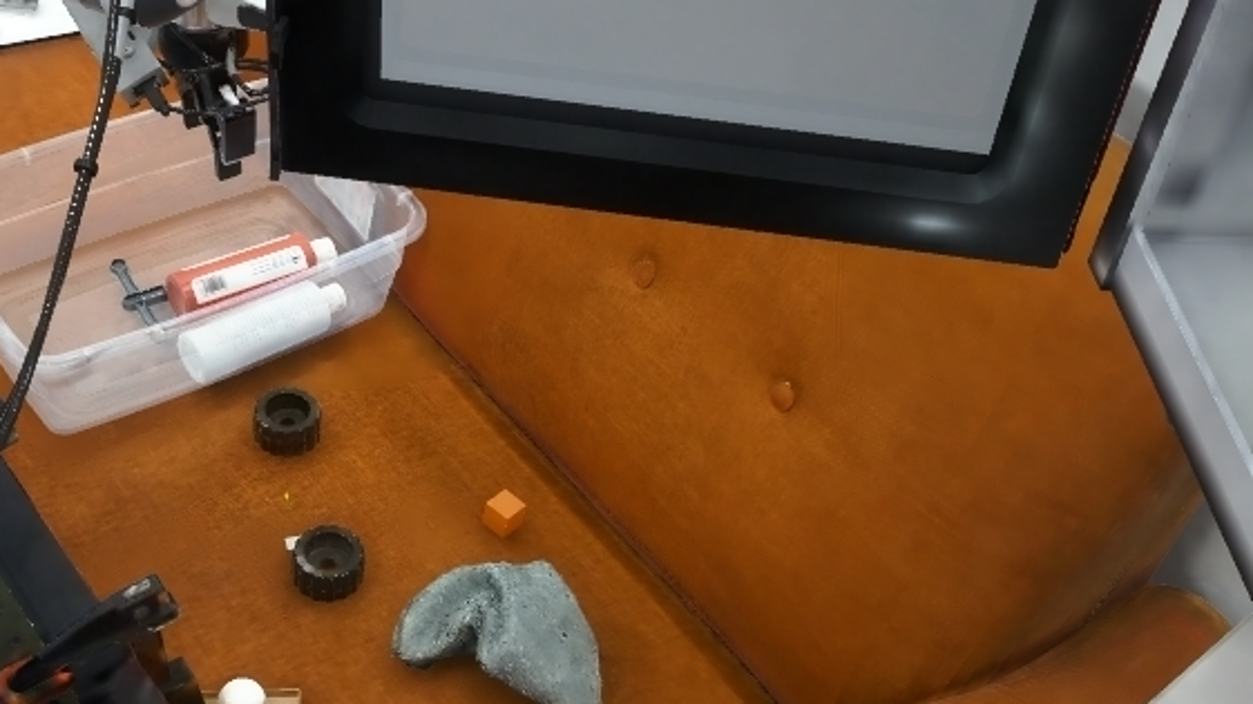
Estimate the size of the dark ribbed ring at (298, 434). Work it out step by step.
Physical size ≈ 6.5 cm
Opposite edges: (287, 386), (287, 457)
Size in the image = 457 - 386 = 71 px
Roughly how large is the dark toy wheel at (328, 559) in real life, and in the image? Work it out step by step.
Physical size ≈ 6.5 cm
Opposite edges: (328, 525), (328, 603)
Size in the image = 603 - 525 = 78 px
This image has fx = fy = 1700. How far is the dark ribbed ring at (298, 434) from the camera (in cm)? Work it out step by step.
Depth = focal length × physical size / size in the image = 1700 × 6.5 / 71 = 155.6 cm
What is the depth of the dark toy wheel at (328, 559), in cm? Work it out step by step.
Depth = focal length × physical size / size in the image = 1700 × 6.5 / 78 = 141.7 cm
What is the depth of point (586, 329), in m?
1.44
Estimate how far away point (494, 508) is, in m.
1.46
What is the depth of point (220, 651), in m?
1.36
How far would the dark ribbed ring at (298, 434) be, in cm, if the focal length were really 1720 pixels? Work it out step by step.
Depth = focal length × physical size / size in the image = 1720 × 6.5 / 71 = 157.5 cm
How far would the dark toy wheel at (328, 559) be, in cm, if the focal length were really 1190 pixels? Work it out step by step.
Depth = focal length × physical size / size in the image = 1190 × 6.5 / 78 = 99.2 cm
